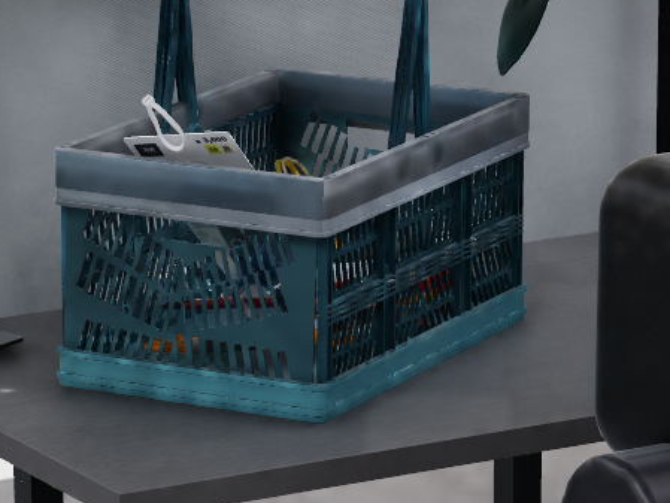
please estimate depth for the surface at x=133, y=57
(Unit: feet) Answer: 10.1 feet
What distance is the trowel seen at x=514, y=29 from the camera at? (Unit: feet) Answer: 9.8 feet
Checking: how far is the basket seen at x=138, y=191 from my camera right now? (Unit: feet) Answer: 9.3 feet
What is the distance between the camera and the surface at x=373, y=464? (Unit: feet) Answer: 9.1 feet
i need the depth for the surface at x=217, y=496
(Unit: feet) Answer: 8.9 feet
